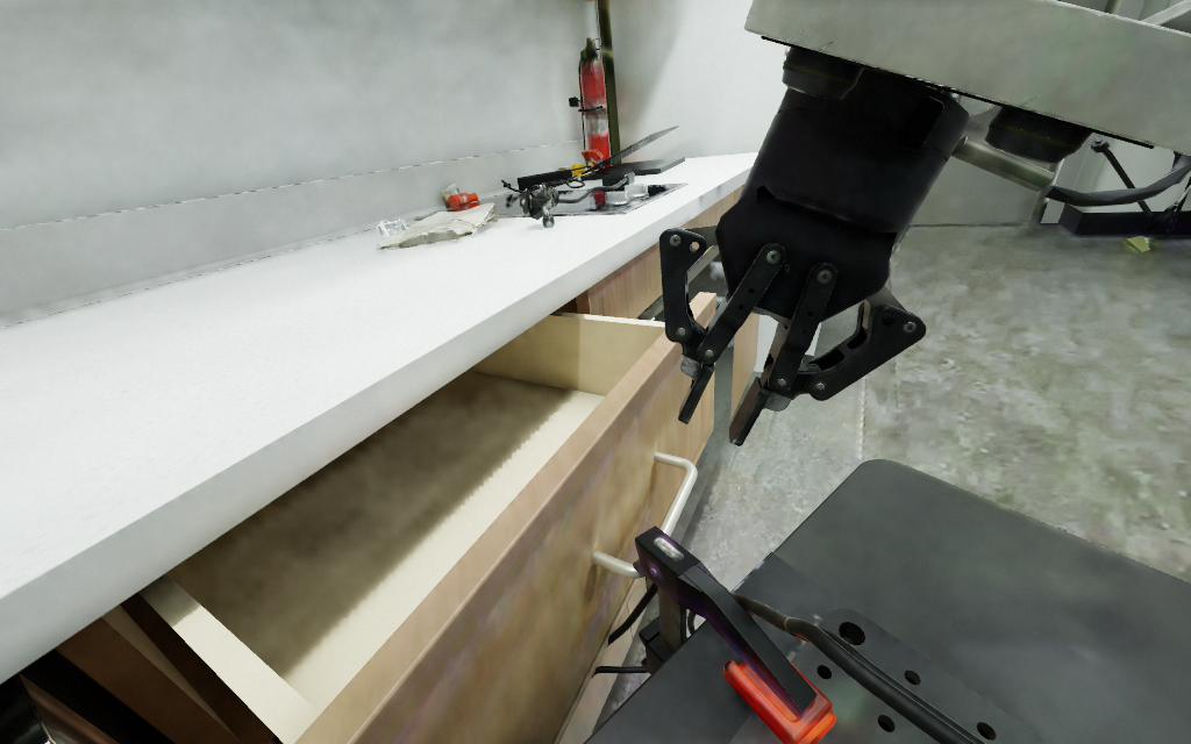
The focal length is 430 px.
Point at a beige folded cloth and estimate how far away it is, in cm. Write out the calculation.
Position in the image: (432, 235)
Edges: (388, 236), (498, 216)
Apparent size = √((498 - 388)² + (236 - 216)²) = 112 px
Real size ≈ 18.3 cm
Depth = focal length × real size / apparent size = 430 × 18.3 / 112 = 70.3 cm
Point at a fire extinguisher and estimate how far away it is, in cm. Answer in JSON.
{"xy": [591, 104], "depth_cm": 137.2}
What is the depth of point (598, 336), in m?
0.48
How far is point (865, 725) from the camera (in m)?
0.17
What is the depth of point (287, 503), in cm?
42.1
